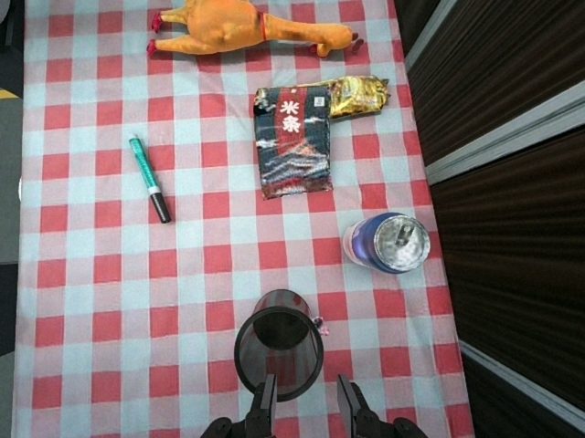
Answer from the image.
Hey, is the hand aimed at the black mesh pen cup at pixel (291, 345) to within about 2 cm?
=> nope
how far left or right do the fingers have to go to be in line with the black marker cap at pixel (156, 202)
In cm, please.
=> 20.7 cm to the left
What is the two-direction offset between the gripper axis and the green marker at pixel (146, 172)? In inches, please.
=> 8.9 in to the left, 8.4 in up
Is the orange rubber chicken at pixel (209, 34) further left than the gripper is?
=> yep
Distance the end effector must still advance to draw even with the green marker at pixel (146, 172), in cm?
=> 13.6 cm
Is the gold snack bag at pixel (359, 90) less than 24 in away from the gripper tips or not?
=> yep
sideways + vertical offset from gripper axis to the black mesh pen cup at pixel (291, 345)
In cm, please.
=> 1.3 cm to the left, 3.5 cm down
